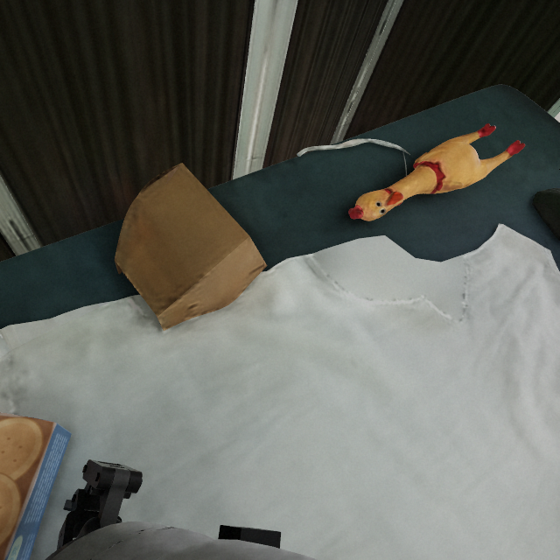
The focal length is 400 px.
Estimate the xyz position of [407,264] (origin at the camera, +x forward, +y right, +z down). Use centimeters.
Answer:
(51.9, 16.6, -2.0)

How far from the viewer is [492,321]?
1.637ft

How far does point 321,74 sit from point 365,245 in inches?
24.20

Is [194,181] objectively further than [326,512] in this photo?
Yes

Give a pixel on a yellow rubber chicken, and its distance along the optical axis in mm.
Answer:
(437, 177), 557 mm

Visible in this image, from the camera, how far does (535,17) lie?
0.93 m

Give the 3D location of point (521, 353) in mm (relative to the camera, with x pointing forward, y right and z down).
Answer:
(482, 292, 89)

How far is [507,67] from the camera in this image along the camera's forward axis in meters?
1.03

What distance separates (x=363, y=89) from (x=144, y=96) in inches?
31.34

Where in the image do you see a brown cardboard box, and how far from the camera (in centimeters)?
(195, 234), 41.8 centimeters

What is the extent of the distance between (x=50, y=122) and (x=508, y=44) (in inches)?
41.49

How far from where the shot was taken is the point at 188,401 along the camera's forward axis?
38.2 cm

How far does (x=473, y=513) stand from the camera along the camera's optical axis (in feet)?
1.25

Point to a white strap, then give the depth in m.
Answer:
(358, 141), 0.620 m

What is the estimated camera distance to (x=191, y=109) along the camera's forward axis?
0.73 metres

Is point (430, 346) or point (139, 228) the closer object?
point (139, 228)

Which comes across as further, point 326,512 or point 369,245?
point 369,245

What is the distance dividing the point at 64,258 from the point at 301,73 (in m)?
0.65

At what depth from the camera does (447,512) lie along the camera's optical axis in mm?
378

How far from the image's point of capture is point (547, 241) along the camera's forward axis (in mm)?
599
